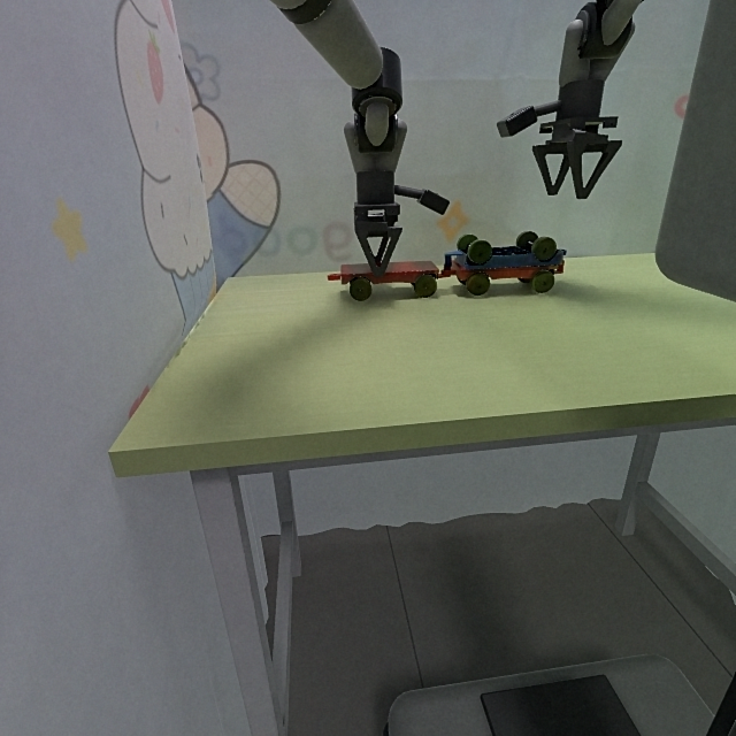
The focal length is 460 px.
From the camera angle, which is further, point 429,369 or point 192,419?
point 429,369

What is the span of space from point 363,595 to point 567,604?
46.8 cm

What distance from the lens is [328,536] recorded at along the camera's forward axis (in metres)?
1.26

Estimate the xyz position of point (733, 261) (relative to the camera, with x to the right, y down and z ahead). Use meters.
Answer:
(0.183, -0.053, 0.229)

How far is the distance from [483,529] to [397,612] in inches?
13.99

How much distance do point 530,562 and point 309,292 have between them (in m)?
0.89

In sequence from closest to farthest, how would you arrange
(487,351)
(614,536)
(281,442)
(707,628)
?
(281,442)
(487,351)
(707,628)
(614,536)

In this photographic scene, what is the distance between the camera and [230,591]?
1.563ft

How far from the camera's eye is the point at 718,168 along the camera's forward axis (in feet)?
0.77

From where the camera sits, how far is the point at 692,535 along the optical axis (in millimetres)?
991

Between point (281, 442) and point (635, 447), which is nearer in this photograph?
point (281, 442)

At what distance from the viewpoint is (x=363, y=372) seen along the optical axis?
47.4 centimetres

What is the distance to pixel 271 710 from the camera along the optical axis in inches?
22.23

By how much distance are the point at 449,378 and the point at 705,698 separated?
0.92 m

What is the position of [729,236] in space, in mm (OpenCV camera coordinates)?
(182, -66, 230)

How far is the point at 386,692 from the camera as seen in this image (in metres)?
0.89

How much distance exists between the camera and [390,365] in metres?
0.49
